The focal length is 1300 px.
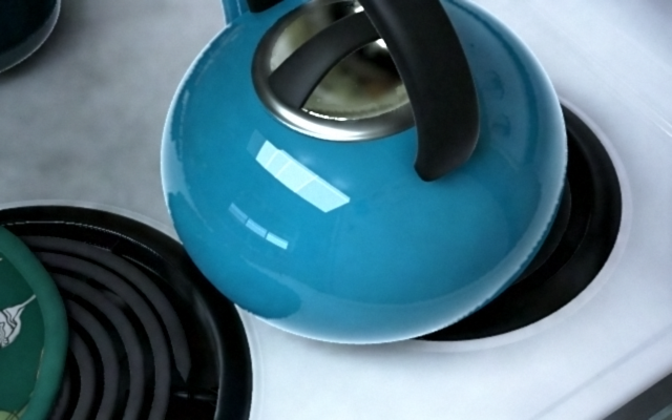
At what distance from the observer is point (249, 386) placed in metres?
0.639

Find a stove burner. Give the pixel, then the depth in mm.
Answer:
[211, 396], 642 mm

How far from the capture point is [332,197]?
575mm

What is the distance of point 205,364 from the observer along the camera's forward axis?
66.1cm

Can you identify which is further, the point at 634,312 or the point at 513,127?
the point at 634,312

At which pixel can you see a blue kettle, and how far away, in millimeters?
(237, 201), 590 millimeters

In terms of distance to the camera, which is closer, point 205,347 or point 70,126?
point 205,347

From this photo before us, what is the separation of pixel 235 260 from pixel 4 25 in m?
0.305

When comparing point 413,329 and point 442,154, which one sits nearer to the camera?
point 442,154

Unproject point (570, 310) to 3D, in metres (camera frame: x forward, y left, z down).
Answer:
(0.660, -0.119, 0.051)

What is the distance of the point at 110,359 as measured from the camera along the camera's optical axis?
646 mm

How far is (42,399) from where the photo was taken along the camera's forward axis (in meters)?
0.626

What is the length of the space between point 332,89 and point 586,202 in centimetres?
17.8

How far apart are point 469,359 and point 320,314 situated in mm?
92

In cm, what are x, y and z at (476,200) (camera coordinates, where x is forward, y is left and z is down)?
(58.2, -6.3, -0.4)

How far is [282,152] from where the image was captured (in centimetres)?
58.3

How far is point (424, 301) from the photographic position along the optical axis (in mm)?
592

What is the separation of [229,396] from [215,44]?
0.568 ft

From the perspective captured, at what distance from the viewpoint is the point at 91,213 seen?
0.714 meters
